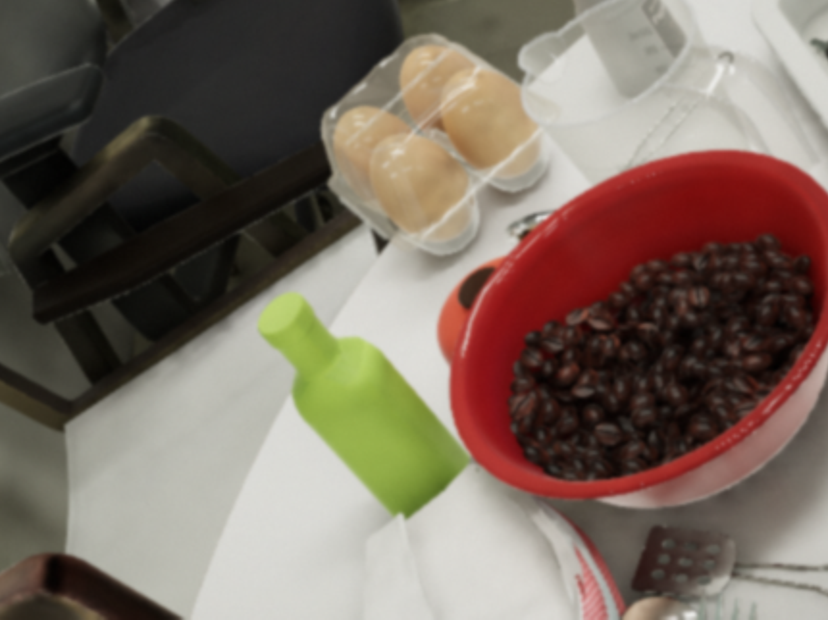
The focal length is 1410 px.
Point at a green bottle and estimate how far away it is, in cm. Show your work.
Position in the image: (428, 455)
Edges: (315, 433), (392, 365)
Apparent span = sqrt((392 - 315)^2 + (433 - 365)^2) = 103 px
Real span: about 4.1 cm
Distance = focal length * real span / apparent span = 1410 * 4.1 / 103 = 56.1 cm
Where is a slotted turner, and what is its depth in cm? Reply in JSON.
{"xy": [719, 574], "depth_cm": 49.4}
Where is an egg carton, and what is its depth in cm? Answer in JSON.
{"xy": [457, 141], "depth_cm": 67.7}
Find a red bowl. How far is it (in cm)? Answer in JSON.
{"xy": [742, 203], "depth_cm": 56.0}
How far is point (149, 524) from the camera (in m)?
1.339
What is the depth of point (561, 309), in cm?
59.3
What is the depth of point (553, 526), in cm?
49.3
